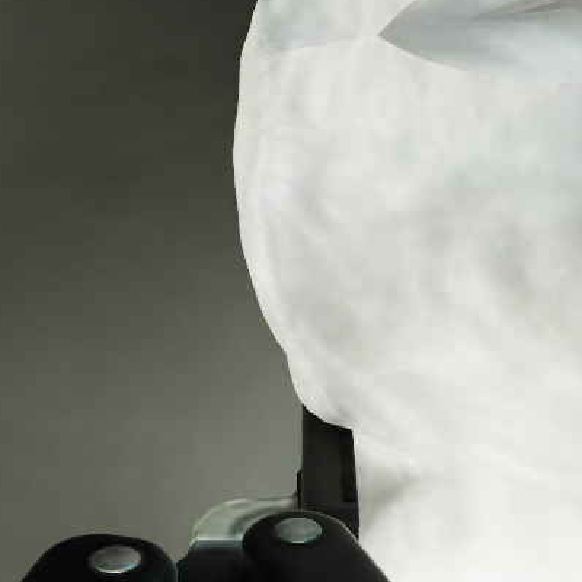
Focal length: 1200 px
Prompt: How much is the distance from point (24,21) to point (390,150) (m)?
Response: About 0.165 m.

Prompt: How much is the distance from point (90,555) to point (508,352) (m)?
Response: About 0.057 m.

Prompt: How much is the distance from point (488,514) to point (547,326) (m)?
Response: About 0.024 m.

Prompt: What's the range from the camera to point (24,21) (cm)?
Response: About 28.0 cm.

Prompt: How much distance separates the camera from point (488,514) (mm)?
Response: About 148 mm.

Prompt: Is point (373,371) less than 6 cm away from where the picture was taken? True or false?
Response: False.

